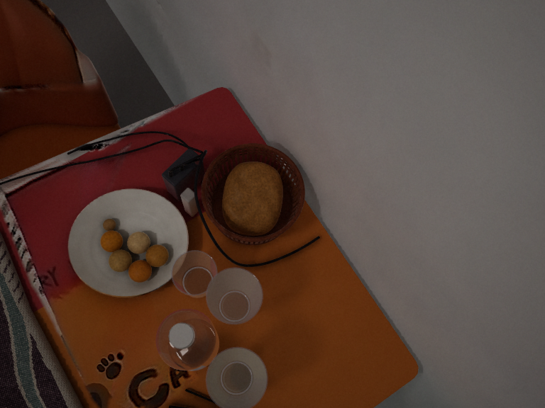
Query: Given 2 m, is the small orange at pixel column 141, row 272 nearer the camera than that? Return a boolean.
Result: true
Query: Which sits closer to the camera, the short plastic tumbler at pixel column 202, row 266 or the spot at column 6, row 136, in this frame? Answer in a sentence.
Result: The nearer to the camera, of the short plastic tumbler at pixel column 202, row 266 and the spot at column 6, row 136, is the short plastic tumbler at pixel column 202, row 266.
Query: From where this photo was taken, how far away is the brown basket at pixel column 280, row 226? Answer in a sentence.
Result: By my estimate, the brown basket at pixel column 280, row 226 is 0.976 m from the camera.
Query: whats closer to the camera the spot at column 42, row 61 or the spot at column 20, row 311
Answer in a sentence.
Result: Of the spot at column 42, row 61 and the spot at column 20, row 311, the camera is closer to the spot at column 20, row 311.
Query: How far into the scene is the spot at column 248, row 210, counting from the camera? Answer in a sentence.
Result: Along the camera's viewing axis, the spot at column 248, row 210 is 0.922 m out.
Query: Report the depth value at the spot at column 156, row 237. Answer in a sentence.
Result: The depth of the spot at column 156, row 237 is 0.955 m.
